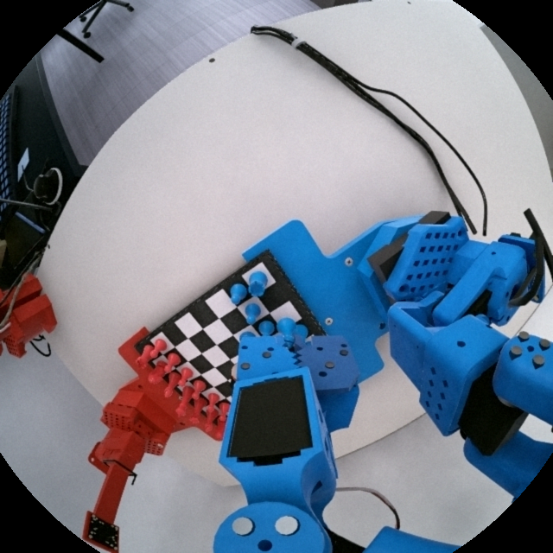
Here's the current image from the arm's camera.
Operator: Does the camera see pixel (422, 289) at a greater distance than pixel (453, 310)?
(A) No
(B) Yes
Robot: (B)
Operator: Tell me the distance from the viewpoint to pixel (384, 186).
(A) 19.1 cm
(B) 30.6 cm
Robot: (A)
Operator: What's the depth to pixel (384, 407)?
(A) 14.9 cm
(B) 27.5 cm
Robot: (B)
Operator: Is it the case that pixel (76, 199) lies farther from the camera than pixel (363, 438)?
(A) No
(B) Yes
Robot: (A)
